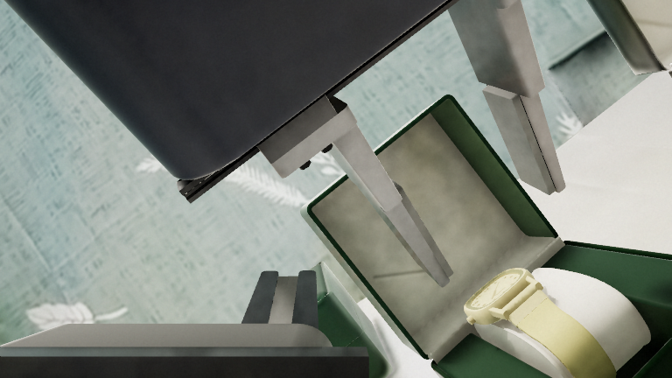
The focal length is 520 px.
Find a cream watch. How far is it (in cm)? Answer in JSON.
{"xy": [592, 361], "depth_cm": 20.4}
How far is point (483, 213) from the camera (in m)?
0.317
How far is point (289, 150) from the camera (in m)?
0.143
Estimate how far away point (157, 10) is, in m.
0.114
